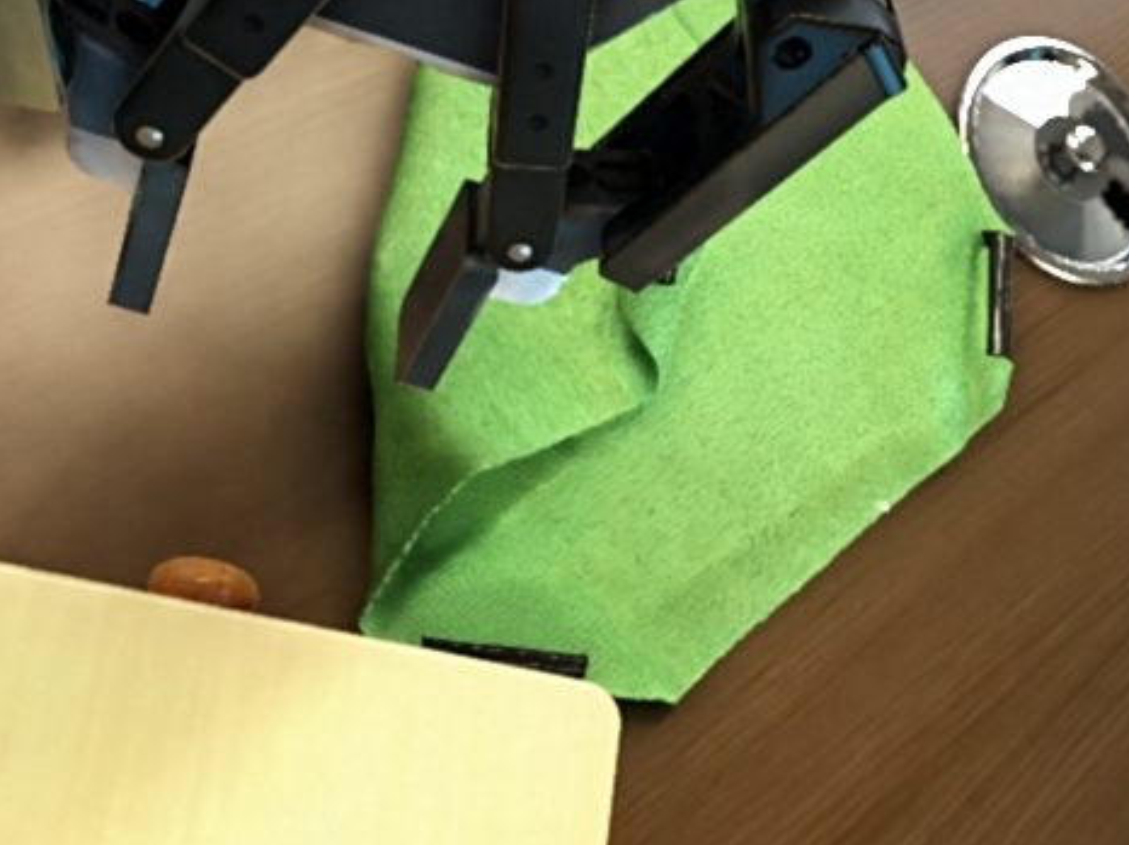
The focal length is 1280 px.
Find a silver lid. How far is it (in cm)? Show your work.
Pixel: (1016, 129)
Edge pixels: (1009, 41), (1128, 279)
Apparent size = √((1128 − 1009)² + (279 − 41)²) = 266 px
Actual size ≈ 9.8 cm
Distance = focal length × actual size ÷ apparent size = 1280 × 9.8 ÷ 266 = 47.2 cm
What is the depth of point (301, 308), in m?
0.356
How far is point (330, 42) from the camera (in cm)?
38.0
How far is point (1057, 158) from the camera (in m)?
0.470
